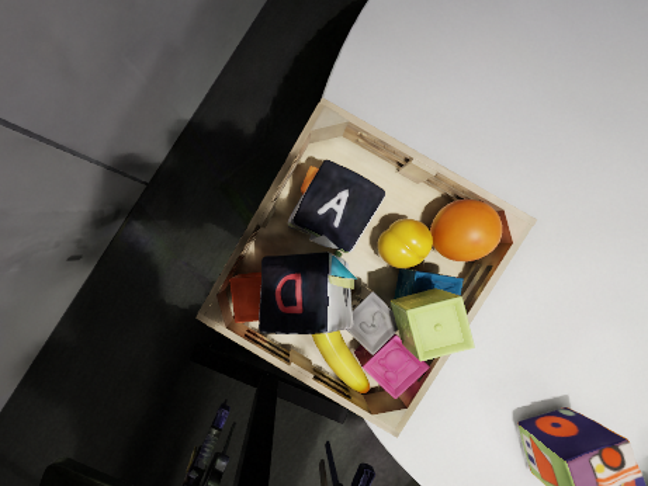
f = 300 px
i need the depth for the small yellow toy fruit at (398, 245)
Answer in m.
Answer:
0.367m, roughly.
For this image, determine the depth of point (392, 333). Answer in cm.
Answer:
I'd estimate 36.5cm.
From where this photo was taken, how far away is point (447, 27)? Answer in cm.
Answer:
Depth: 43.6cm.
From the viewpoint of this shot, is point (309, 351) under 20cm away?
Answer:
no
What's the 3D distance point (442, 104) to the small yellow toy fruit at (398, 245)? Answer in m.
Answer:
~0.204m
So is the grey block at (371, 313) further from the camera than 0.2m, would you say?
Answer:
yes
